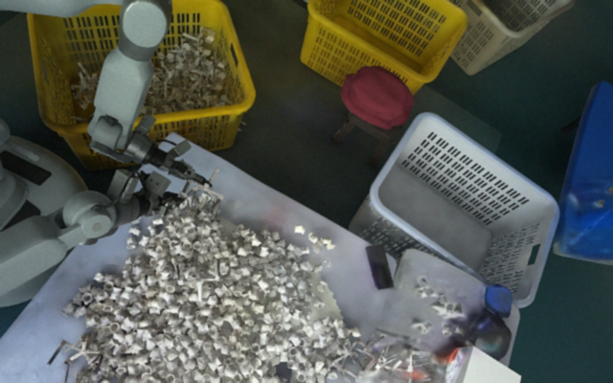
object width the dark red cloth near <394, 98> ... 1 foot
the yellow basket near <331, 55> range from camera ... 7 feet
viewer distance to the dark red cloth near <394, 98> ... 6 feet
